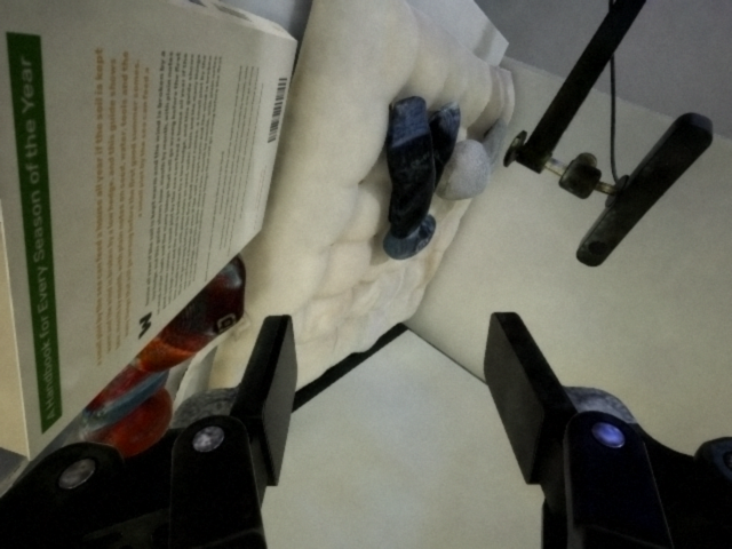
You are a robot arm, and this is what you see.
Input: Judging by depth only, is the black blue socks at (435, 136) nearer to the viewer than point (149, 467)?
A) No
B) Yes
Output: A
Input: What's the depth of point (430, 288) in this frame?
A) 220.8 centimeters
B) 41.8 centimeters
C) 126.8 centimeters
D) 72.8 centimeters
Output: D
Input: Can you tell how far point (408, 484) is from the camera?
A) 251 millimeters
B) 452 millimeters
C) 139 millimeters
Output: B
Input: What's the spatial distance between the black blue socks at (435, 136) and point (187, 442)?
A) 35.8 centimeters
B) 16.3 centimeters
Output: A
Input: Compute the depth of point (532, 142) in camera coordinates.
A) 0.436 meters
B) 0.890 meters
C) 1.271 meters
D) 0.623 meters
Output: A
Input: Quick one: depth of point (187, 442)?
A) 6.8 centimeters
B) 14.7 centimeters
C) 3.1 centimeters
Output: A
